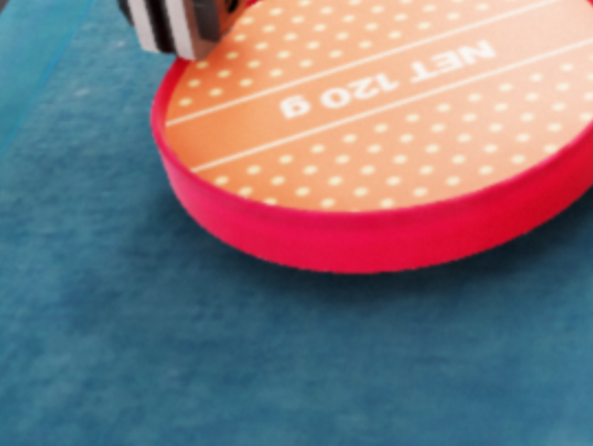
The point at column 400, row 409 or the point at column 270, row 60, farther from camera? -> point at column 270, row 60
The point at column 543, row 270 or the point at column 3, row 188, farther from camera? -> point at column 3, row 188
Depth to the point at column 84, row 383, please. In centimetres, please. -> 40.6
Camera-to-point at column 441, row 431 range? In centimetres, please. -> 37.2
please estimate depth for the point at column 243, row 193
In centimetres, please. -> 41.2
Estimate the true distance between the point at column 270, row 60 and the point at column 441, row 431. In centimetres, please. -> 12.4
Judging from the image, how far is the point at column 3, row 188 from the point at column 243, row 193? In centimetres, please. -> 8.9
